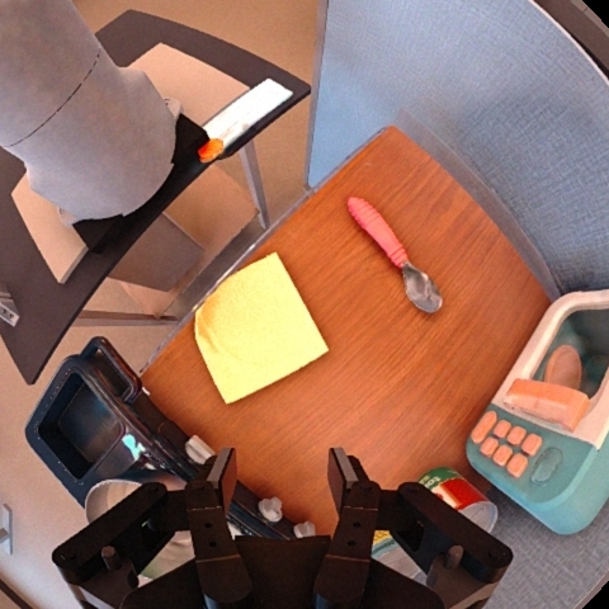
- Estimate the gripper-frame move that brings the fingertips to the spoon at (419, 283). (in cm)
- Right: 13.4 cm, up: 10.8 cm, forward: 12.5 cm
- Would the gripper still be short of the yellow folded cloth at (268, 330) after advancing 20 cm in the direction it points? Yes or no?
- No
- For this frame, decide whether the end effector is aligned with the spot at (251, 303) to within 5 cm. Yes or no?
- No
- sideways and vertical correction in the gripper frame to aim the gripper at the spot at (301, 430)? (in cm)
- Right: 1.8 cm, down: 3.2 cm
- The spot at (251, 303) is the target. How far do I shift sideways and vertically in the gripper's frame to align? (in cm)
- Left: 2.7 cm, up: 8.8 cm
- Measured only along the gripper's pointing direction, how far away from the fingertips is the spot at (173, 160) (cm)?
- Approximately 11.4 cm
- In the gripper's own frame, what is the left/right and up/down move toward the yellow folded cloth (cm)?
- Left: 1.2 cm, up: 6.4 cm
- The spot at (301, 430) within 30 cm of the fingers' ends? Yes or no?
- Yes
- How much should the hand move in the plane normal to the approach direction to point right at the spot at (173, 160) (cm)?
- Left: 10.9 cm, up: 23.1 cm
